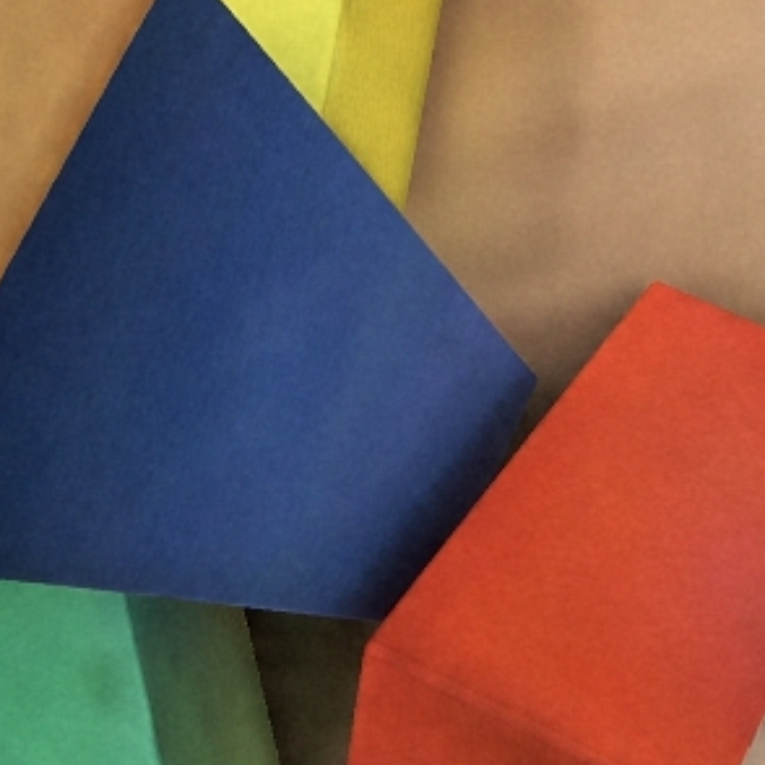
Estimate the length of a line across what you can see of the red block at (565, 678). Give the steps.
Actual span ≈ 3.7 cm
Endpoints: (401, 598), (741, 764)
Span in the image = √((741 - 401)² + (764 - 598)²) = 378 px
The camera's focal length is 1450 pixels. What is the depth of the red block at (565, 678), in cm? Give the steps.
Depth = focal length × actual span / span in the image = 1450 × 3.7 / 378 = 14.2 cm
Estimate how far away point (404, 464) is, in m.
0.15
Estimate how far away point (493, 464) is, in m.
0.19
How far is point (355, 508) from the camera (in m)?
0.14
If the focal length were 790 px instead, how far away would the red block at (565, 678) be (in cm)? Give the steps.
Depth = focal length × actual span / span in the image = 790 × 3.7 / 378 = 7.7 cm
